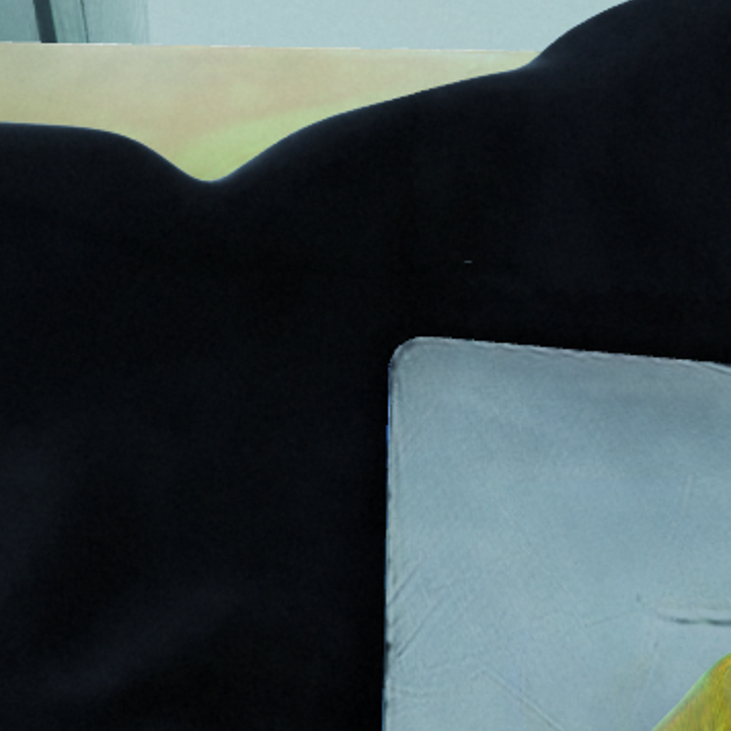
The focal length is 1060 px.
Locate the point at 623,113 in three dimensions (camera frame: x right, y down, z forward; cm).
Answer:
(6.8, -6.8, 29.6)

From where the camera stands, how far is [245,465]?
258mm

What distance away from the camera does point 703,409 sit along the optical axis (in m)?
0.278

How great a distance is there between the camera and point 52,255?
25.9cm

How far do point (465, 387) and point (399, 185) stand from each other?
5.7 cm

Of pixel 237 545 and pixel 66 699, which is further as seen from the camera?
pixel 237 545

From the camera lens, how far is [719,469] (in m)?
0.268

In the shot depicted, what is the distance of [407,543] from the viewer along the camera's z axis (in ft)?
0.807

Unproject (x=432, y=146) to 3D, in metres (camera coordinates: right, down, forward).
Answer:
(0.017, -0.059, 0.290)

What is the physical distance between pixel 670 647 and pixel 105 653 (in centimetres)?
12.1

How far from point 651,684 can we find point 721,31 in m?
0.167

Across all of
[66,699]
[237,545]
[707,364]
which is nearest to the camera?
[66,699]

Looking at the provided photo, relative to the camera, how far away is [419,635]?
23.3 centimetres

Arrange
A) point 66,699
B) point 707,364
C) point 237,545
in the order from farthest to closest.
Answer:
point 707,364
point 237,545
point 66,699

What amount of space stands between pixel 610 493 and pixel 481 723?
0.066 meters

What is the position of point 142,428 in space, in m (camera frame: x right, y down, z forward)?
(-0.055, 0.015, 0.256)

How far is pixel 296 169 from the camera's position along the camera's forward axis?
0.279m

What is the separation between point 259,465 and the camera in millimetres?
260

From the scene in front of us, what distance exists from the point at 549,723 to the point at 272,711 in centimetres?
5.7

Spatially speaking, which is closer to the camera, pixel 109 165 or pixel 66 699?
pixel 66 699

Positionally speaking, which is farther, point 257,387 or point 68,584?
point 257,387

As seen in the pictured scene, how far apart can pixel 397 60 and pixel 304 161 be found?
0.394 ft

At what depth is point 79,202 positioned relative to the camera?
262 millimetres
